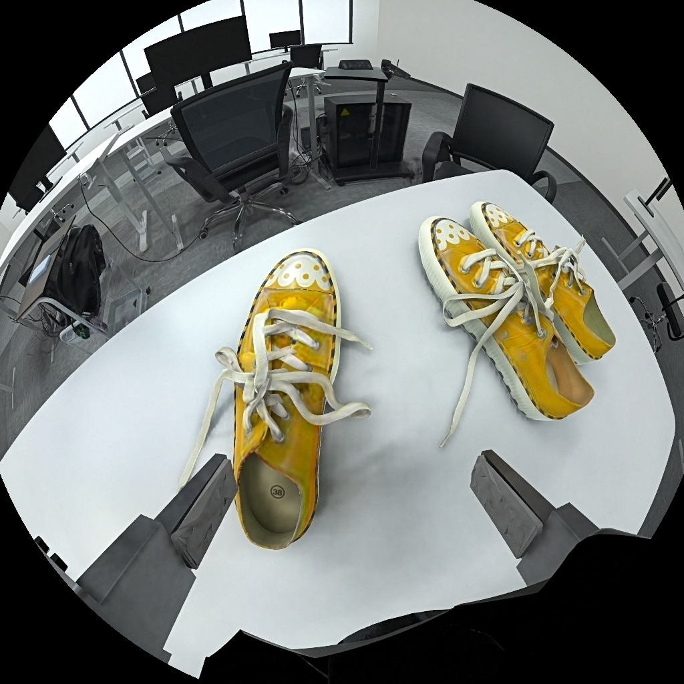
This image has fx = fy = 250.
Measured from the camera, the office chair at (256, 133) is 73 cm away.
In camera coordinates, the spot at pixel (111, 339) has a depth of 23 cm.
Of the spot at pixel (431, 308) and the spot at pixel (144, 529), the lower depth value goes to the spot at pixel (144, 529).
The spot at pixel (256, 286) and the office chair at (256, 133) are 95 cm apart.
